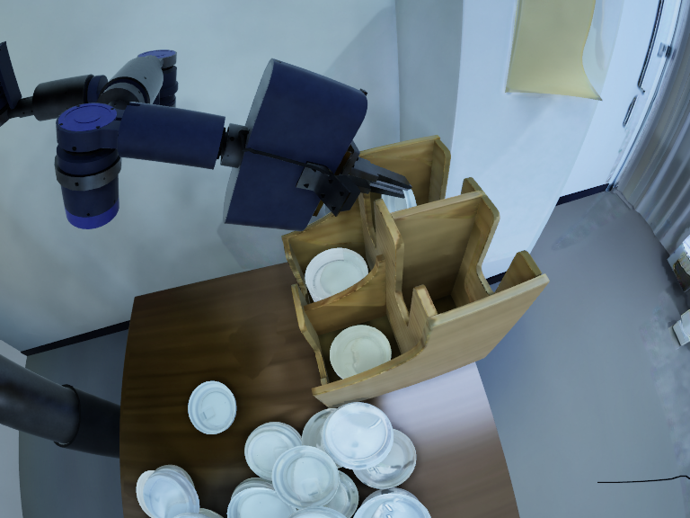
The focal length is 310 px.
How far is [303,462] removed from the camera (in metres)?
0.315

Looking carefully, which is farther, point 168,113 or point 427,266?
point 427,266

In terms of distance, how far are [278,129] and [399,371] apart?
25.4 cm

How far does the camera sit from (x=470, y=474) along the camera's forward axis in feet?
1.003

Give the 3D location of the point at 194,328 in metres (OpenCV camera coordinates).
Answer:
(-0.259, 0.120, 0.478)

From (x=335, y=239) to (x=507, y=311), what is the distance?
0.886 feet

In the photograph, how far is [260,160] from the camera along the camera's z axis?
0.763 feet

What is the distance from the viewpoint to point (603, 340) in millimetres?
1275

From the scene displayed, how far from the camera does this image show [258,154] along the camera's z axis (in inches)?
8.96

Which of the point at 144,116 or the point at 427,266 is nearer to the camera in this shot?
the point at 144,116

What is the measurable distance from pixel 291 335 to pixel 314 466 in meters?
0.200

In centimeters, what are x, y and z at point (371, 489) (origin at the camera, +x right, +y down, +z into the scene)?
(3.4, 29.2, 31.4)

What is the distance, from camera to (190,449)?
358 millimetres

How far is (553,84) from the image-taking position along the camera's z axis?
1.957ft

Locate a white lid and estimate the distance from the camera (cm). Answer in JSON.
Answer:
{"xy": [350, 448], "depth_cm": 31.3}

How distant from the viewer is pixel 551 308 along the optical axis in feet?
4.753

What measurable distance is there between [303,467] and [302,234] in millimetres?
307

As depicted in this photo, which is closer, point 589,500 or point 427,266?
point 427,266
